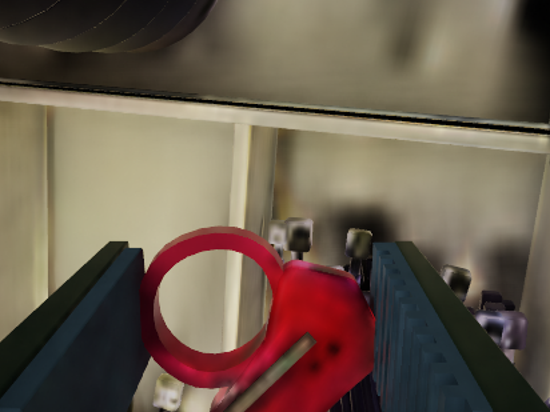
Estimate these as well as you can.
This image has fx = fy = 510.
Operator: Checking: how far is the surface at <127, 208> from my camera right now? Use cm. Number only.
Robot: 20.9
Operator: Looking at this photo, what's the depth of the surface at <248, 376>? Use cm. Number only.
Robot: 9.3
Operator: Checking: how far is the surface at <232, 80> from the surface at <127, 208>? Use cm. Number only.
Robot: 6.8
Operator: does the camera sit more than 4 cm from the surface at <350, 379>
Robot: Yes.
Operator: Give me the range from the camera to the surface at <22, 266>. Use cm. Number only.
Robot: 20.5
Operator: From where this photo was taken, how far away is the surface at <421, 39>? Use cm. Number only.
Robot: 17.5
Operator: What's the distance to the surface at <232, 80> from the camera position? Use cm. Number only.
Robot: 19.1
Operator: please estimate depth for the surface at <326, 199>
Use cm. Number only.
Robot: 19.1
